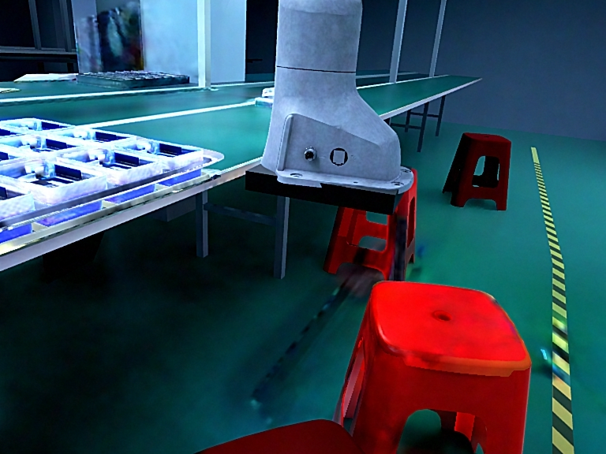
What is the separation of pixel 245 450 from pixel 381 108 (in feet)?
4.443

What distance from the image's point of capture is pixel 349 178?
59.4 cm

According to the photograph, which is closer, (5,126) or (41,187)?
(41,187)

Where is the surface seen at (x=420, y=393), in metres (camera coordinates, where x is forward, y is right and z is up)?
(0.843, 0.219, -0.312)

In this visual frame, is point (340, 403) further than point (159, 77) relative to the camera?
No

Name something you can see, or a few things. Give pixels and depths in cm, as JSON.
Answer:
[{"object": "red plastic stool", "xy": [467, 388], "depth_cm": 83.3}, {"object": "ribbed tray", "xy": [150, 77], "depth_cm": 183.9}, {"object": "plastic tray", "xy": [17, 221], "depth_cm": 38.8}]

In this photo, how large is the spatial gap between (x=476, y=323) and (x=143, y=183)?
72.6 centimetres

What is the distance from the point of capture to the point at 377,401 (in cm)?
86.0

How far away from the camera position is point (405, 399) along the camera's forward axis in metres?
0.848

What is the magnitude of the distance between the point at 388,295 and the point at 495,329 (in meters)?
0.227

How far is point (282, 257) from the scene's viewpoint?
6.701 feet

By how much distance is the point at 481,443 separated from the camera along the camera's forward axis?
115.8 cm

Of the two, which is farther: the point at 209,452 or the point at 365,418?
the point at 365,418

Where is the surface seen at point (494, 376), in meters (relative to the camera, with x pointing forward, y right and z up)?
(0.822, 0.349, -0.273)

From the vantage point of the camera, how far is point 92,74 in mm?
1800

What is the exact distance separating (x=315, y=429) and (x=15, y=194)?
482 mm

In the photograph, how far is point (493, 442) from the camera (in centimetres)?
85.7

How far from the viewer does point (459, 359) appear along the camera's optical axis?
81.7cm
